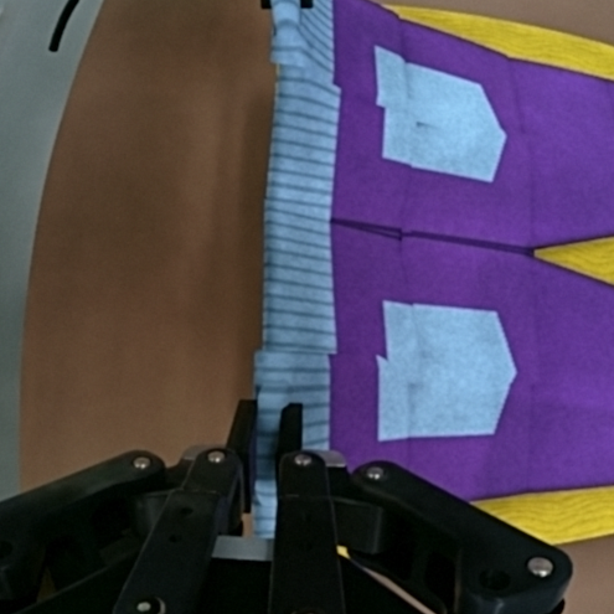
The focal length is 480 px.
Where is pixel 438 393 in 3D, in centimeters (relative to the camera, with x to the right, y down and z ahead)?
(6.5, 4.3, 22.8)

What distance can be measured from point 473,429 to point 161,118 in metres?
0.322

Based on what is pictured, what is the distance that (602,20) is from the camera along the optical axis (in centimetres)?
37.9

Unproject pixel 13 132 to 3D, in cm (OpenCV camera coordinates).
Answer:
(-84.2, -50.7, 112.6)

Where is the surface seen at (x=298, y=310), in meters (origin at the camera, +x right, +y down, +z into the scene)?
(-0.004, 0.002, 0.200)

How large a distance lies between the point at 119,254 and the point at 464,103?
26.2 cm

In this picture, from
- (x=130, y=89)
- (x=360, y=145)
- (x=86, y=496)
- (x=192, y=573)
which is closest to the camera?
(x=192, y=573)

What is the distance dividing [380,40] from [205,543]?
256 millimetres

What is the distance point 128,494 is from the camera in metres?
0.101

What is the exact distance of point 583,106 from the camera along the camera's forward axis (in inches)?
10.79

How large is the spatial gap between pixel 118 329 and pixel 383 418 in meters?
0.215

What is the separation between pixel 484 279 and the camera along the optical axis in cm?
24.9

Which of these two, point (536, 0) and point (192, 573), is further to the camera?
point (536, 0)

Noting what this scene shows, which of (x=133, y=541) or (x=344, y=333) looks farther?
(x=344, y=333)

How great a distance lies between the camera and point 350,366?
0.659ft

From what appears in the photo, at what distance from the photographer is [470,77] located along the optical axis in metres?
0.261

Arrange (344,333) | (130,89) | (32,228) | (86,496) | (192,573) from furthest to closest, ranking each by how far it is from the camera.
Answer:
(32,228) → (130,89) → (344,333) → (86,496) → (192,573)

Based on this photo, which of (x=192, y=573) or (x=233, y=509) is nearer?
(x=192, y=573)

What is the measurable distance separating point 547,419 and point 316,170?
18.8 centimetres

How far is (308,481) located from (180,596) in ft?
0.153

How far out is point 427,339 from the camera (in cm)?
23.4

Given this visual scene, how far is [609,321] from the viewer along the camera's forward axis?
0.832 feet

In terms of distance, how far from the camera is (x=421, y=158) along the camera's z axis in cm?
24.7
